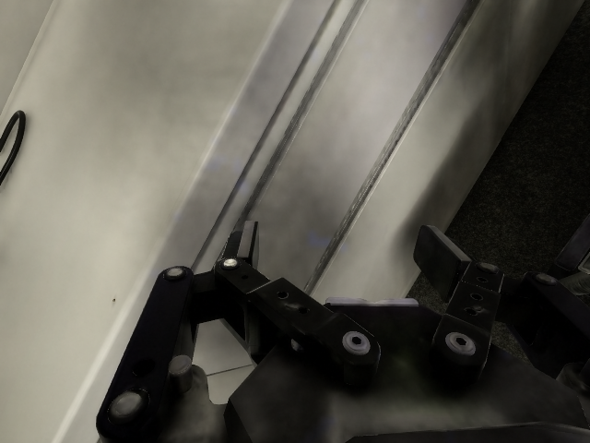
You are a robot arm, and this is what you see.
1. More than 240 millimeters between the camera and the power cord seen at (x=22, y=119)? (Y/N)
Y.
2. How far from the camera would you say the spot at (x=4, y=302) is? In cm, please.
That's 32.4 centimeters.
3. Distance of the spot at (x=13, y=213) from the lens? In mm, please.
Somewhere near 377 millimeters.
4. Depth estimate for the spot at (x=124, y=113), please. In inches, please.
About 10.6 inches from the camera.
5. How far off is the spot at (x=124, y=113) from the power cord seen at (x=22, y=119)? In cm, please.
roughly 29.6 centimeters
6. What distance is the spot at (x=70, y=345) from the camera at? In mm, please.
About 228 millimeters from the camera.
